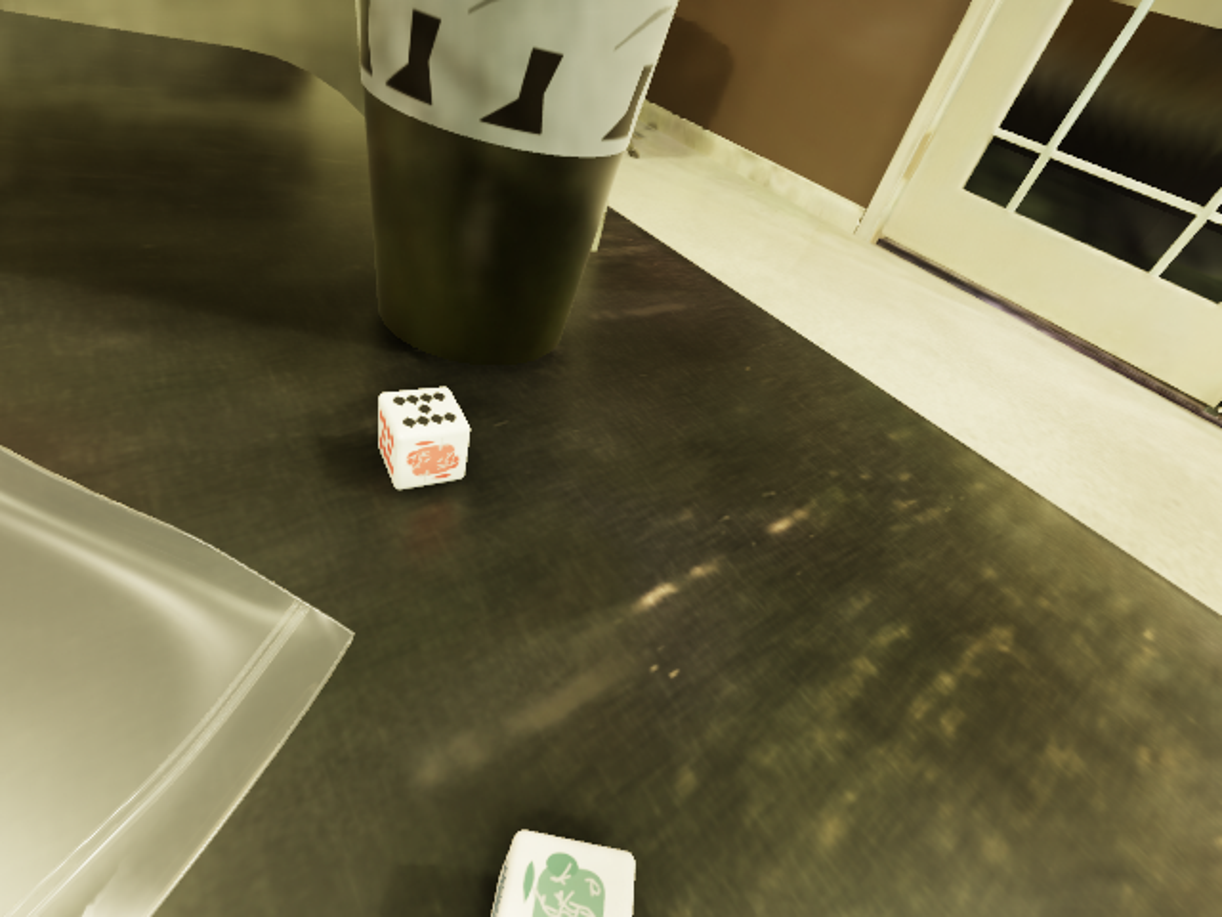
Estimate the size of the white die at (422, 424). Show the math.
Actual span ≈ 2.1 cm
Endpoints: (419, 390), (428, 485)
Apparent span = √((428 - 419)² + (485 - 390)²) = 95 px
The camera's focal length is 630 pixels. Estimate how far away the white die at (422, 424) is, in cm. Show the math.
Distance = focal length × actual span / apparent span = 630 × 2.1 / 95 = 13.9 cm
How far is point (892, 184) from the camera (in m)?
1.742
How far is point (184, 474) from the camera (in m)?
0.130
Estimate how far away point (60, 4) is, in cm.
15.6
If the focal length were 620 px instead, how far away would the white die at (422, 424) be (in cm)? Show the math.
Distance = focal length × actual span / apparent span = 620 × 2.1 / 95 = 13.7 cm
